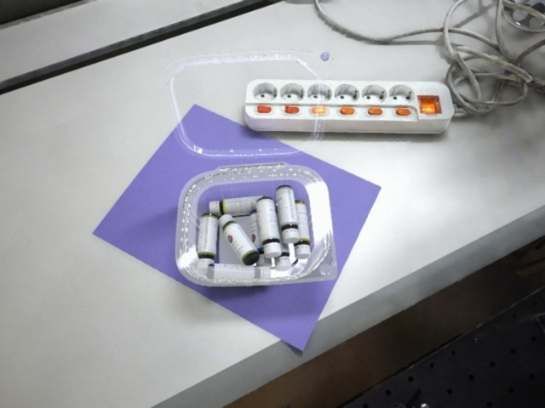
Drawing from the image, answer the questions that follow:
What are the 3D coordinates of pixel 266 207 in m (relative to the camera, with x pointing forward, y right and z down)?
(0.521, -0.008, 0.005)

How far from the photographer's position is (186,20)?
75.4cm

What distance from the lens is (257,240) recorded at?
52.4 centimetres

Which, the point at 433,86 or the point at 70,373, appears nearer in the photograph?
the point at 70,373

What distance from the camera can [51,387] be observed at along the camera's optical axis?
1.548ft

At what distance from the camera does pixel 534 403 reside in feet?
1.423

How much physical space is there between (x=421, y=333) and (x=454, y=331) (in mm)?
99

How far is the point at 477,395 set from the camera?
0.438 m

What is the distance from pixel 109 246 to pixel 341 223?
0.322 meters

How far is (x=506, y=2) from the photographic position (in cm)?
70.5

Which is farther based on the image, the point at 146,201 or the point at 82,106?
the point at 82,106

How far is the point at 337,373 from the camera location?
1140 millimetres

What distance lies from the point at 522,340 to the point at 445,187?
0.735ft

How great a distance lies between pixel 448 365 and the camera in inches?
17.78

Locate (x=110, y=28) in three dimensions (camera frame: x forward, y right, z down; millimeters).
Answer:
(741, -300, -325)

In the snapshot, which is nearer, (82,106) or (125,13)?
(82,106)

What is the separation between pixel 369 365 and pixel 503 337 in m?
0.752
